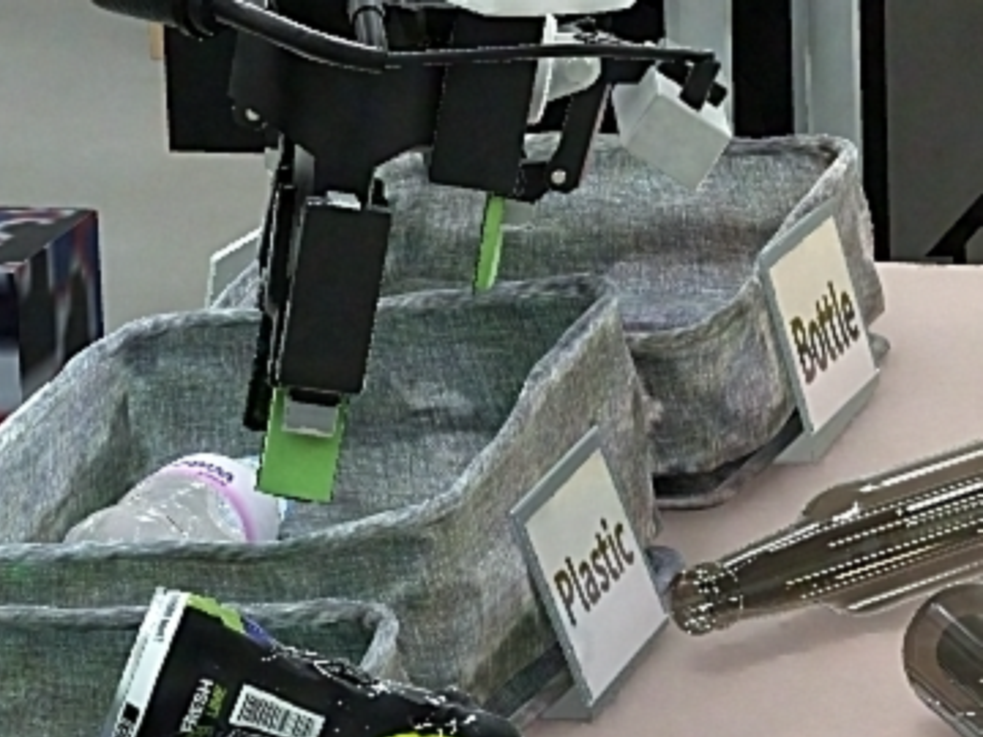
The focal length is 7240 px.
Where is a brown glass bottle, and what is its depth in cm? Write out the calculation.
Pixel: (864, 544)
Edges: (816, 497), (854, 616)
Size in pixels = √((854 - 816)² + (616 - 497)²) = 125 px
Actual size ≈ 4.8 cm
Depth = focal length × actual size / size in pixels = 7240 × 4.8 / 125 = 278.0 cm
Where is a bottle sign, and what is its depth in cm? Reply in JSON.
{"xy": [806, 318], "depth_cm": 302.4}
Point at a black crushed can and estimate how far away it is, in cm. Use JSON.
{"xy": [309, 711], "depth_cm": 232.9}
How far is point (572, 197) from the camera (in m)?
3.21
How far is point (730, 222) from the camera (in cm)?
318.0
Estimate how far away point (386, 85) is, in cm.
224.9
